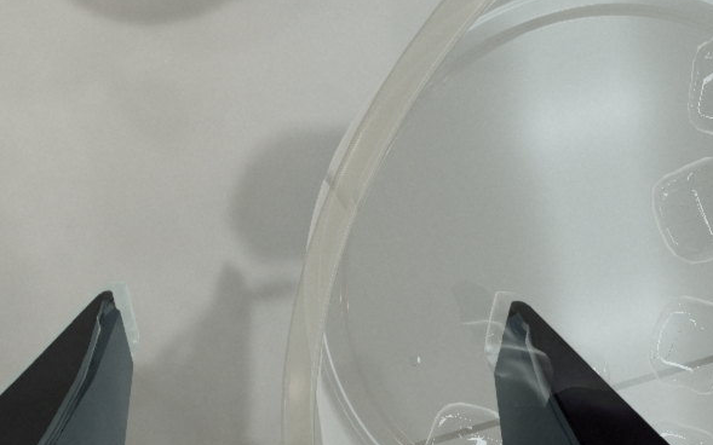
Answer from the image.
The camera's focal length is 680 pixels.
| 3D distance between the point at (241, 220) and the point at (257, 40) (inches) | 1.5 |
| 3D distance between the point at (235, 317) and the point at (263, 339) (inches) | 0.3 |
| 3D distance between the point at (97, 131) and the point at (275, 114) (inches) | 1.5 |
| the point at (241, 220) camera distance (inches) | 6.0 |
| lens-to-point at (263, 339) distance (inches) | 6.2 |
